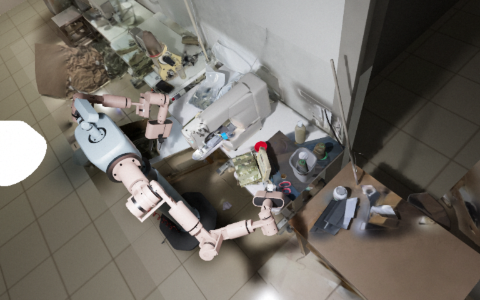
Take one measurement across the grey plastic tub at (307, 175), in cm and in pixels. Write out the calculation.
Actual size ~ 15.6 cm
Opposite edges: (294, 173), (314, 153)
Size in the image = sqrt((314 - 294)**2 + (173 - 153)**2) = 28 px
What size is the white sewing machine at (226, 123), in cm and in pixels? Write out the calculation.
Actual size ~ 61.2 cm
Opposite edges: (191, 156), (267, 87)
Size in the image = sqrt((267 - 191)**2 + (156 - 87)**2) = 103 px
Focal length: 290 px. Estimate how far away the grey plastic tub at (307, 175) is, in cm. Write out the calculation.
Distance from the camera = focal length * actual size / size in the image = 290 * 15.6 / 28 = 161.6 cm
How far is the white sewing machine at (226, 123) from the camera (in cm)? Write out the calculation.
Distance from the camera = focal length * actual size / size in the image = 290 * 61.2 / 103 = 172.3 cm
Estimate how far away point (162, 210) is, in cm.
197.1
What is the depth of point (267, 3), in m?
1.459
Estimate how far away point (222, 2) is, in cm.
178.3
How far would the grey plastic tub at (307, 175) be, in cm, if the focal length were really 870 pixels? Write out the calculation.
Distance from the camera = focal length * actual size / size in the image = 870 * 15.6 / 28 = 484.7 cm
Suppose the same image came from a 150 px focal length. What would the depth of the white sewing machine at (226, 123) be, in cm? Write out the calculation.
Distance from the camera = focal length * actual size / size in the image = 150 * 61.2 / 103 = 89.1 cm
